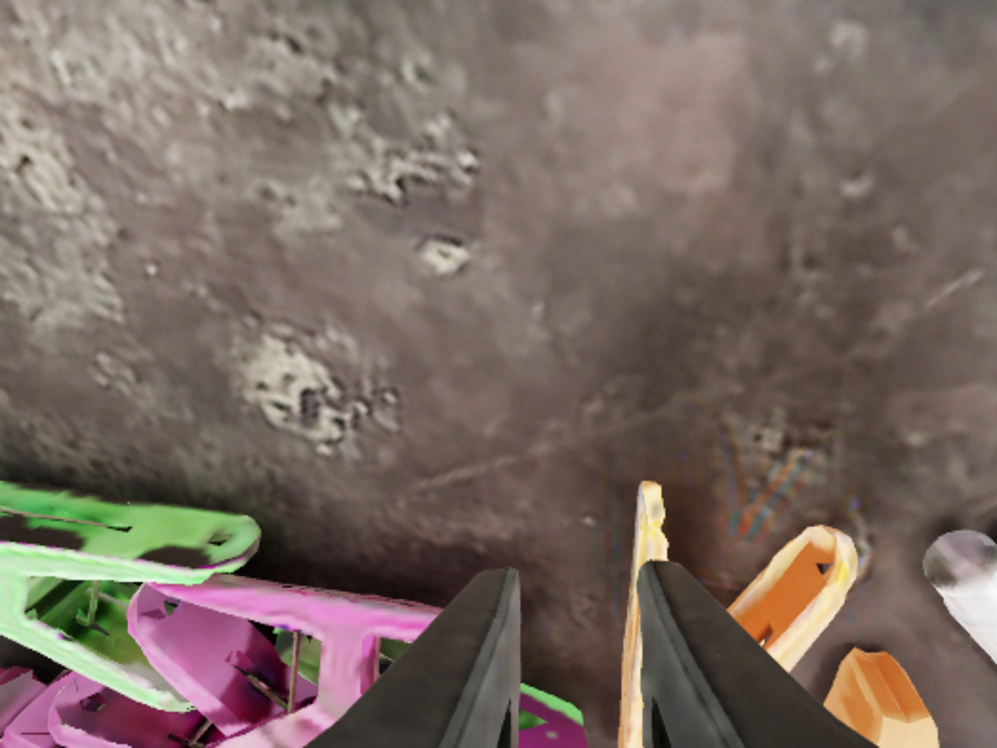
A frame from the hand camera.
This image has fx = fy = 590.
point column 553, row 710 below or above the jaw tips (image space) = below
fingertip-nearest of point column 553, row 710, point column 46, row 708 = point column 553, row 710
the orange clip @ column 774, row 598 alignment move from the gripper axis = right by 32 mm; down by 12 mm
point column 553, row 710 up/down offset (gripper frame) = down by 38 mm
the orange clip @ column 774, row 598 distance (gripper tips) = 37 mm
